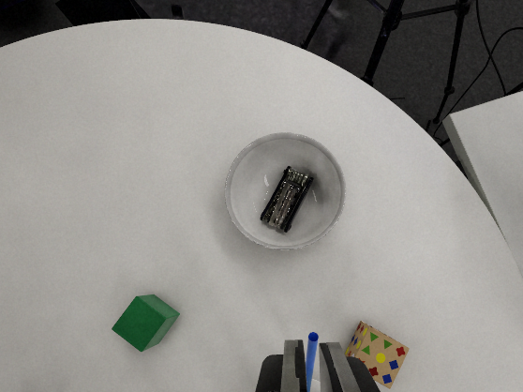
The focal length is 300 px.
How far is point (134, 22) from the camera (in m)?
0.506
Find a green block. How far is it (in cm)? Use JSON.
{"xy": [158, 315], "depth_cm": 37.4}
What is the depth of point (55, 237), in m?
0.441
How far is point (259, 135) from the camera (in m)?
0.469
